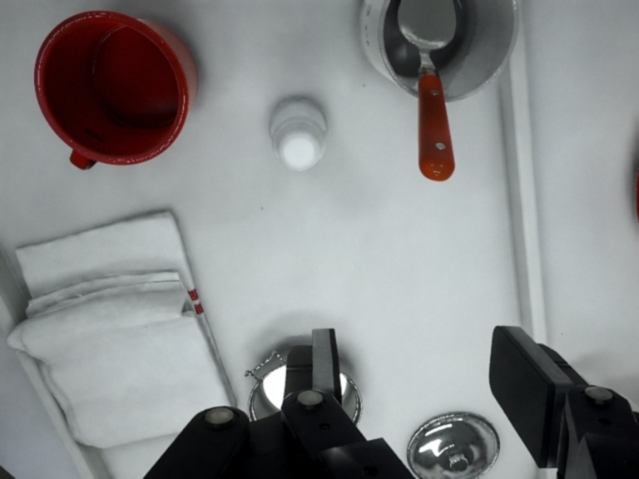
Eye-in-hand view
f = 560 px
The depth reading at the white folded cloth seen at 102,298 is 464mm.
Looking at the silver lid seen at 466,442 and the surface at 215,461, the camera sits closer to the surface at 215,461.
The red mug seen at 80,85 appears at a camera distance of 392mm.
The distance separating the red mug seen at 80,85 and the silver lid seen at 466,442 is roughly 460mm.
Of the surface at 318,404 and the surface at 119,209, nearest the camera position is the surface at 318,404.
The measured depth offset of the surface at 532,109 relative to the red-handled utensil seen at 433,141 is 157mm.
